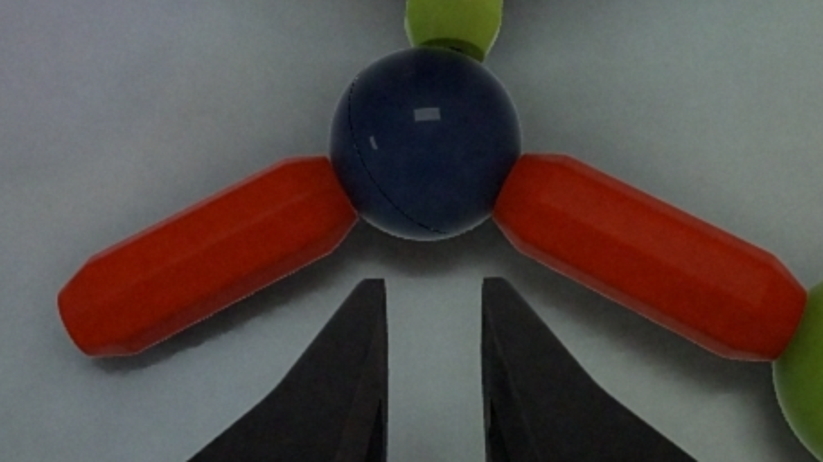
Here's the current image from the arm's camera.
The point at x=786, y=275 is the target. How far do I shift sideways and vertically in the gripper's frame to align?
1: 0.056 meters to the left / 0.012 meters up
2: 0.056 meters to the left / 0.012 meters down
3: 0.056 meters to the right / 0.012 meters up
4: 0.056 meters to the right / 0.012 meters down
4
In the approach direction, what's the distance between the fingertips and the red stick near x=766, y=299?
0.018 meters.
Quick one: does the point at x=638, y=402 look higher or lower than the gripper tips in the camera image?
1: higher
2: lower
2
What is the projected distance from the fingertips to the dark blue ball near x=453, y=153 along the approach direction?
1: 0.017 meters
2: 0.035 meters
2
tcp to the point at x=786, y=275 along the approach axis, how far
0.023 meters.
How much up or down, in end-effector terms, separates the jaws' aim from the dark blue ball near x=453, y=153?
0.004 meters up.
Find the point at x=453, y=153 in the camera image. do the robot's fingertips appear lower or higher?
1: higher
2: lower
2
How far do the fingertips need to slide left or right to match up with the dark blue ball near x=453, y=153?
0.004 meters to the right.
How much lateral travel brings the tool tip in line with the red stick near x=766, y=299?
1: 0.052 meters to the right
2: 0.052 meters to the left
1
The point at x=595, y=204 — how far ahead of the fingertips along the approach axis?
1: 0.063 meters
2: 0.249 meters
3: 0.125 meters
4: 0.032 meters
4
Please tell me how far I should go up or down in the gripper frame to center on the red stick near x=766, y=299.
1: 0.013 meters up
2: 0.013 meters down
2
